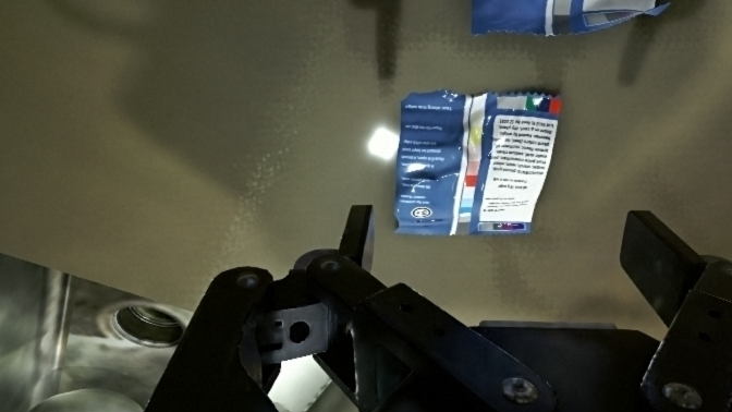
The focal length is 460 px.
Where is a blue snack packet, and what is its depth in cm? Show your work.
Position in the image: (478, 149)
Edges: (396, 160), (548, 166)
Span in the image = sqrt((548 - 396)^2 + (166 - 160)^2) = 152 px
True span ≈ 6.5 cm
Distance from the camera = focal length * true span / span in the image = 460 * 6.5 / 152 = 19.7 cm
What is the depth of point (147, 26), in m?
0.176
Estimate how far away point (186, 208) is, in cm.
23.0
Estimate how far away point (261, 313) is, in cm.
10.3
